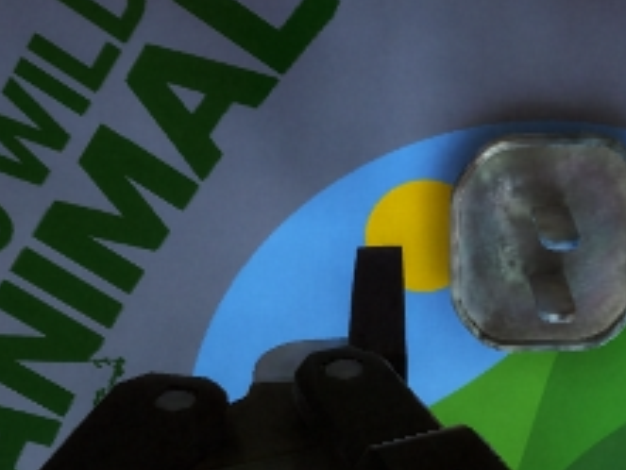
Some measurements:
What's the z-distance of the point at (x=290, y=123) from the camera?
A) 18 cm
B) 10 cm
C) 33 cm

A

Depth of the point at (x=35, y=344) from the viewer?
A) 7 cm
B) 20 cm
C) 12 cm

B

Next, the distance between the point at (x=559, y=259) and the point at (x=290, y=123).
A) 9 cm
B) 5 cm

B

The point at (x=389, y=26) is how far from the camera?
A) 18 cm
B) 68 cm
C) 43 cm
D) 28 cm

A

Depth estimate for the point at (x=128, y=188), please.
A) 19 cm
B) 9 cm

A

